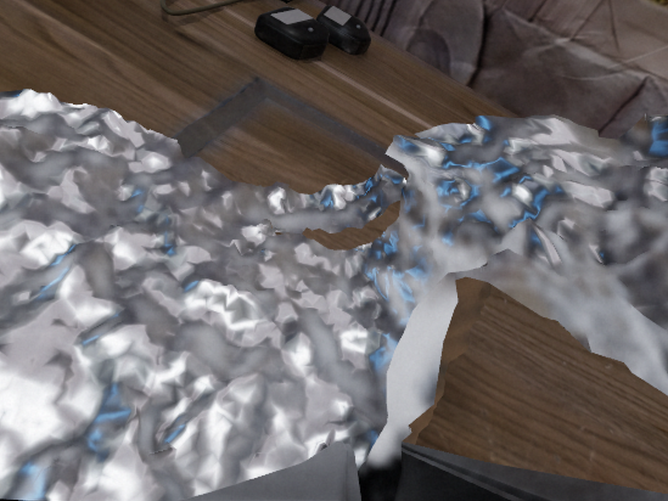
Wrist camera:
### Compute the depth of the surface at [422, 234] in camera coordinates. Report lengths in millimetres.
159 mm or so.

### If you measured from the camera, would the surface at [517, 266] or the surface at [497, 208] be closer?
The closer one is the surface at [517, 266].

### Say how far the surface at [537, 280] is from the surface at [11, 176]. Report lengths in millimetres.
Estimated: 153 mm.

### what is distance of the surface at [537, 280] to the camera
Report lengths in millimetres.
It's about 63 mm away.

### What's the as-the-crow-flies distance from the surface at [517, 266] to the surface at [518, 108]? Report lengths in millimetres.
Just about 604 mm.

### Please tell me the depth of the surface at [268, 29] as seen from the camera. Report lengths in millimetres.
Approximately 421 mm.

